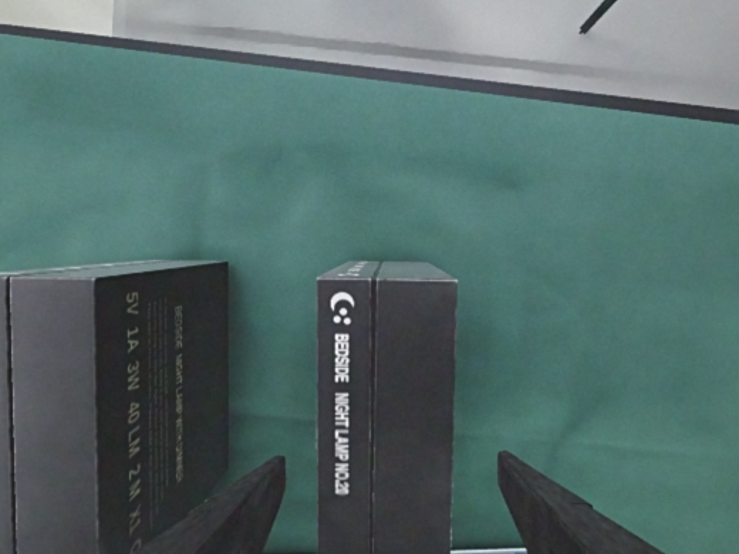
Question: Where does point (x=105, y=370) sit, left or right, with respect to the gripper?
Answer: left

Question: Does pointing the jaws straight at the dark grey box near (x=401, y=317) require an upward or a downward shift in the gripper camera image?
Answer: up

Question: What's the straight-line gap from fingertip to point (x=114, y=233)? In cm, please.
Answer: approx. 22.8 cm

Question: How far ahead, along the approach direction, is the dark grey box near (x=401, y=317) from the gripper fingers? In cm, please.
Answer: approx. 0.8 cm

Question: What depth would a depth sensor at the camera report for point (x=105, y=370)? In cm, please.
Answer: approx. 11.1 cm

